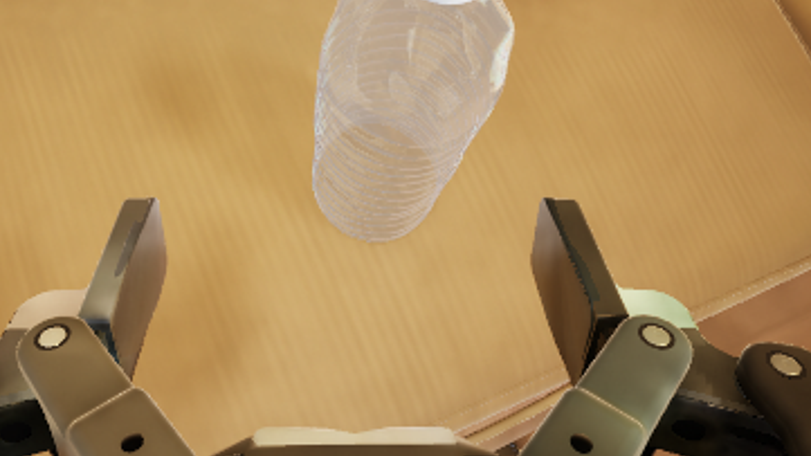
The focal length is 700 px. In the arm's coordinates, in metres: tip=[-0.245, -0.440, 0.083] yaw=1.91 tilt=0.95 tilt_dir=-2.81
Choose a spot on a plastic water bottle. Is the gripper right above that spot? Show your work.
Plastic water bottle: at (376, 57)
Where the gripper would land: (340, 301)
Error right in the picture ≈ 0.008 m
Error up in the picture ≈ 0.043 m
Picture right, in the arm's axes = (cos(yaw), sin(yaw)) = (cos(1.91), sin(1.91)) = (-0.333, 0.943)
Picture up, in the arm's axes = (-sin(yaw), cos(yaw)) = (-0.943, -0.333)
Move = error right × picture right + error up × picture up = 0.008 × (-0.333, 0.943) + 0.043 × (-0.943, -0.333) = (-0.043, -0.007) m
Target = tip + move = (-0.245, -0.440) + (-0.043, -0.007) = (-0.288, -0.447) m
Length of the move = √((-0.043)² + (-0.007)²) = 0.044 m
Lined up (within 0.02 m)? 0.044 ≥ 0.02, so no
